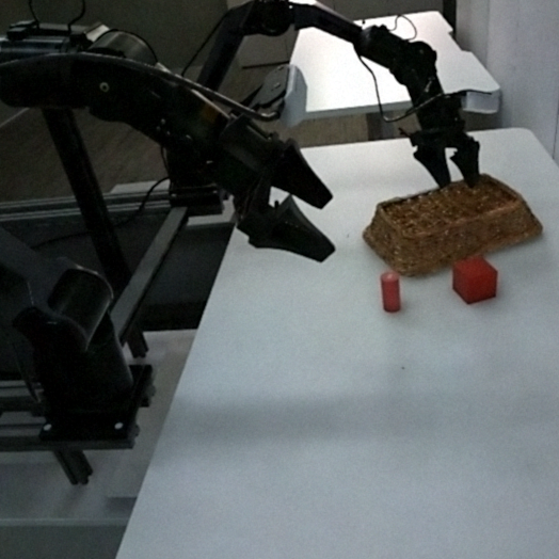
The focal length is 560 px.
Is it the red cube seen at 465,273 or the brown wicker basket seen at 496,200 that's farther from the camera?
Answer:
The brown wicker basket.
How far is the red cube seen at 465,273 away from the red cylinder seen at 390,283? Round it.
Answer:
Approx. 5in.
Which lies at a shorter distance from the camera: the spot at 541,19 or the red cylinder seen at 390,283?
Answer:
The red cylinder seen at 390,283.
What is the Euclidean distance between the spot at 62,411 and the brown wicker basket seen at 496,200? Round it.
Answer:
Approx. 31in.
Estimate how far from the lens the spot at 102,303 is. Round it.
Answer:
Approx. 26in.
